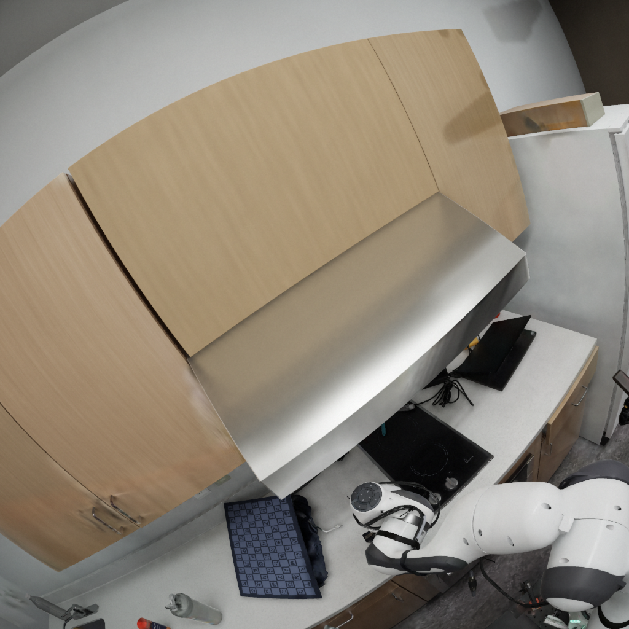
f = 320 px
The estimated depth of point (49, 476) from the camera is 52.9 cm.
Point (563, 287) is at a depth of 110.4 cm.
Looking through the camera, the blue checkered panel @ (260, 545) is about 93.3 cm away.
Taking depth into account, point (242, 23) and the dark blue cloth @ (314, 541) are 174.6 cm apart.
The box @ (559, 114) has a depth from the camera of 73.9 cm.
The camera is separated from the light wood panel @ (460, 156) by 79.6 cm.
The dark blue cloth @ (314, 541) has a depth from the camera of 88.4 cm.
